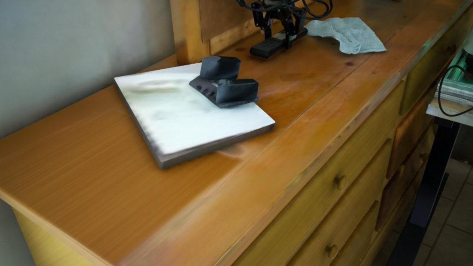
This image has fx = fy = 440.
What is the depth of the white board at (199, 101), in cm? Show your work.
Real size ~ 23.6 cm
Opposite edges: (135, 124), (256, 81)
Apparent size = sqrt((256 - 135)**2 + (124 - 81)**2) = 128 px
Depth = focal length * real size / apparent size = 440 * 23.6 / 128 = 81.1 cm
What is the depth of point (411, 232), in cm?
157.7
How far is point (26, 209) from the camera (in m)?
0.645
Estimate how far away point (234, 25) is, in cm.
109.8
